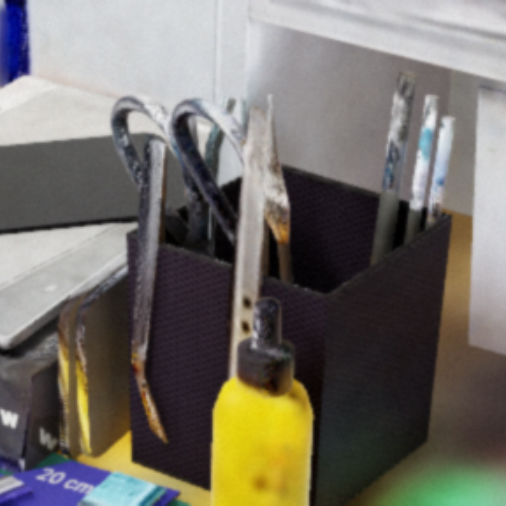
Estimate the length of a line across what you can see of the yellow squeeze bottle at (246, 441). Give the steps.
Physical size ≈ 3.4 cm
Opposite edges: (212, 440), (310, 443)
Size in the image = √((310 - 212)² + (443 - 440)²) = 98 px
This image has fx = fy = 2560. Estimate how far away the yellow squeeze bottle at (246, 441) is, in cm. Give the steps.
Distance from the camera = focal length · physical size / size in the image = 2560 · 3.4 / 98 = 88.8 cm
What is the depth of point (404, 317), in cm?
93.8
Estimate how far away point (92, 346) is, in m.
0.95
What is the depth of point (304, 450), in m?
0.89
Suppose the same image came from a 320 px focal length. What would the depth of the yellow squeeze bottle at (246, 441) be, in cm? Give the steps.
Distance from the camera = focal length · physical size / size in the image = 320 · 3.4 / 98 = 11.1 cm
